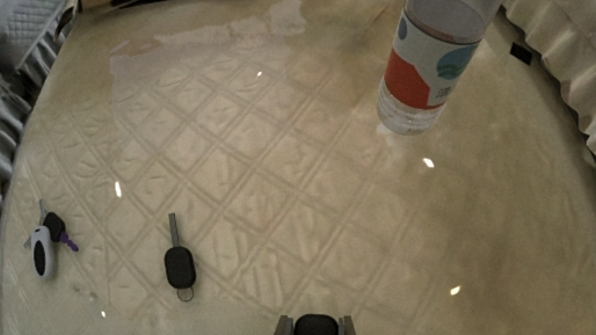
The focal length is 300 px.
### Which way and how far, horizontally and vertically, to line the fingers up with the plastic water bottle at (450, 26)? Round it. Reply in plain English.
0.08m to the right and 0.18m up in the gripper frame.

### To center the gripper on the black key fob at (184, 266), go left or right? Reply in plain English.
Left, as far as I can tell.

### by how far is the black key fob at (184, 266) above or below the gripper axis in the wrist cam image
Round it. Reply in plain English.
Estimate: 0.01m up.

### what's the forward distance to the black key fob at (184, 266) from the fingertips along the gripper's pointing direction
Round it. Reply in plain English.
Around 0.05m to go.

